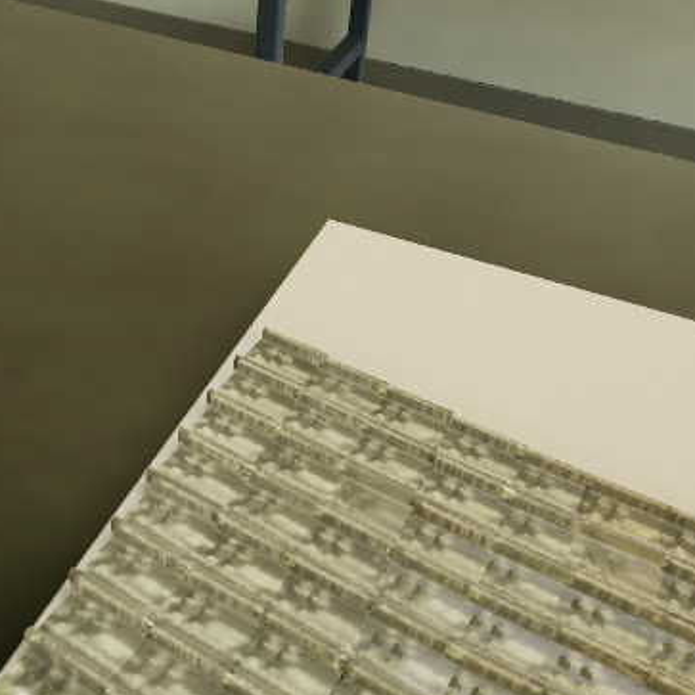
Input: How far does the spot at <98, 690> lie from the point of view of this shot?
Output: 14.2 cm
Input: Does the spot at <584, 159> appear closer to the camera than the spot at <119, 648> in this picture?
Output: no
Input: The spot at <425, 104> or the spot at <642, 303>: which one is farther away from the camera?
Output: the spot at <425, 104>
Input: Work out how far the spot at <514, 600> is from the camera's viewpoint.
Output: 16.3 cm
Input: I want to know how far the spot at <579, 403> is from the camera.
Output: 21.2 cm
Input: Estimate how far the spot at <642, 303> lies from the spot at <514, 600> in the physical scene.
Output: 15.5 cm
Input: Let me check the distance from the spot at <98, 690> to the spot at <584, 159>.
Output: 29.0 cm
Input: Tell me how far it is between the spot at <119, 648> and the spot at <425, 104>.
Output: 29.6 cm
